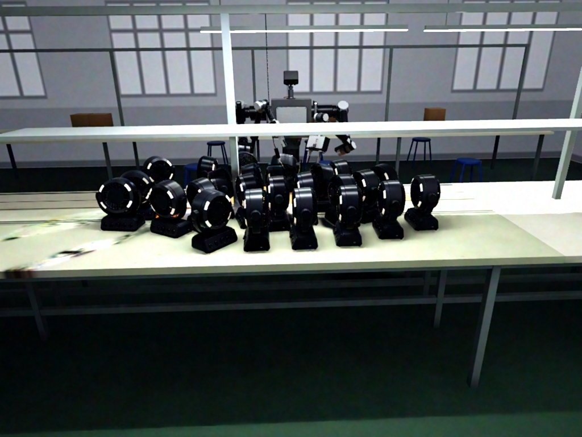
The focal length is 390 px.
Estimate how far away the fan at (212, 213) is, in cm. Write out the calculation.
Actual size: about 28.2 cm
Edge pixels: (212, 189), (214, 251)
Size in the image = sqrt((214 - 212)^2 + (251 - 189)^2) = 62 px
Distance = focal length * actual size / size in the image = 390 * 28.2 / 62 = 177.4 cm
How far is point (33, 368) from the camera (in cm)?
217.1
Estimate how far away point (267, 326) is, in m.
2.500
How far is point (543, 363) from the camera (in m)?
2.161
